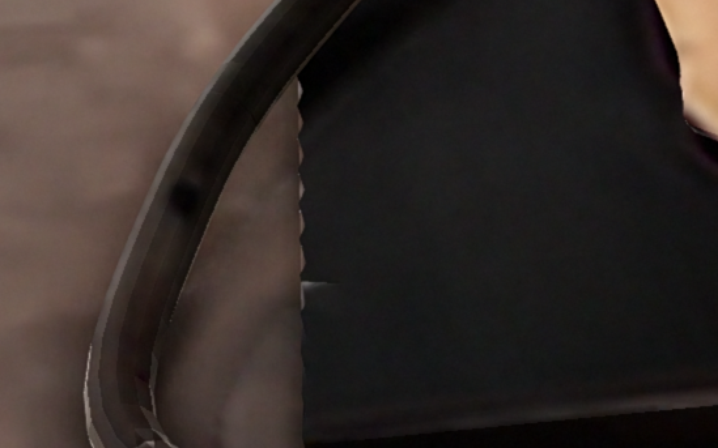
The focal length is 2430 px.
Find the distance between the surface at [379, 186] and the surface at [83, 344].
3.2 cm

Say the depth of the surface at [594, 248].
22.5 cm

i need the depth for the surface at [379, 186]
23.6 cm

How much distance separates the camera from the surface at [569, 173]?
23.4 cm

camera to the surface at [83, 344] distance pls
23.4 cm

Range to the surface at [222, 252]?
24.3 cm

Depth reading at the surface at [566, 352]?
21.4 cm

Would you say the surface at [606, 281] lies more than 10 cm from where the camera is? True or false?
true

